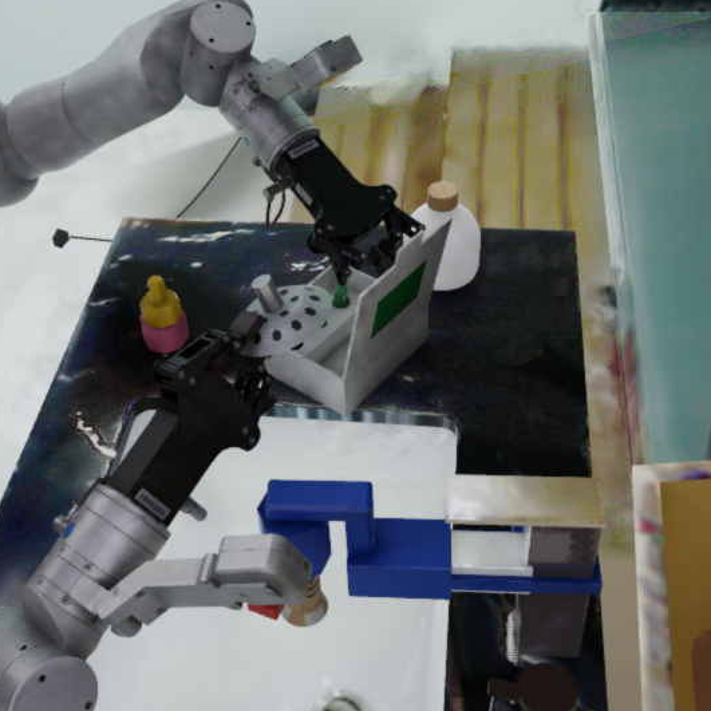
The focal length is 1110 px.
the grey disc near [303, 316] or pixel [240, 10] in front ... the grey disc near [303, 316]
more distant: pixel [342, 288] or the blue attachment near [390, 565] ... pixel [342, 288]
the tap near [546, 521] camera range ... 71 cm
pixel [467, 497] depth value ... 73 cm
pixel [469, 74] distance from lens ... 274 cm
